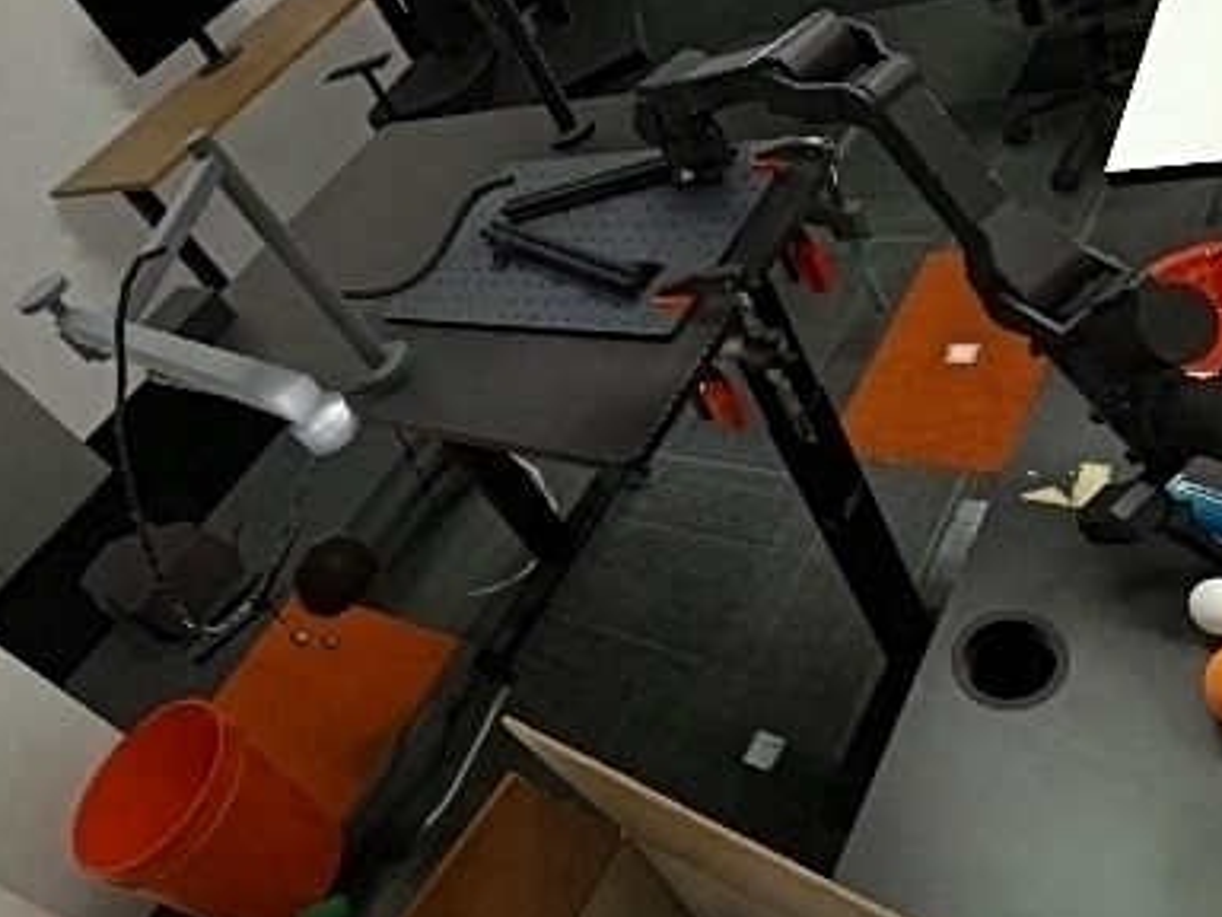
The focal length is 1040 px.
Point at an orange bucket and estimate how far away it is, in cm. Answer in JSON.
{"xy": [163, 832], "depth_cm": 192.0}
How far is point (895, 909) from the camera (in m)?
0.721
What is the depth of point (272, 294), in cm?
152.0
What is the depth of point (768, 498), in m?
2.076
